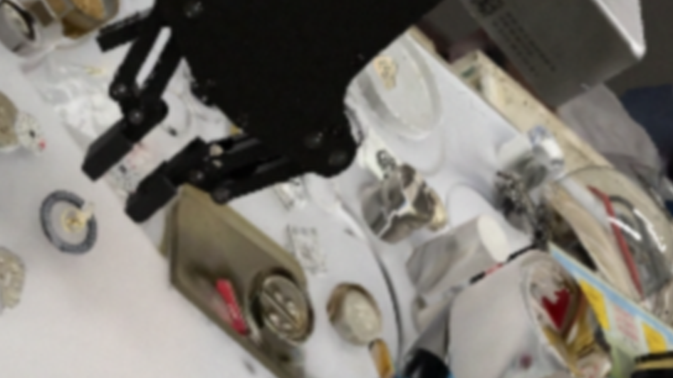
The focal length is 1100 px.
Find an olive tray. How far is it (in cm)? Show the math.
Location: (278, 307)
Edges: (171, 218), (309, 338)
Apparent size = √((309 − 171)² + (338 − 218)²) = 183 px
Real size ≈ 7.8 cm
Distance from the camera = focal length × real size / apparent size = 1100 × 7.8 / 183 = 46.9 cm
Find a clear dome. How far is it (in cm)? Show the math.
Location: (644, 235)
Edges: (595, 165), (667, 273)
Apparent size = √((667 − 595)² + (273 − 165)²) = 130 px
Real size ≈ 7.7 cm
Distance from the camera = focal length × real size / apparent size = 1100 × 7.7 / 130 = 65.2 cm
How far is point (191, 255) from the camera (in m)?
0.447
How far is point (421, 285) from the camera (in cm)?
56.2
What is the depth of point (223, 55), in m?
0.360
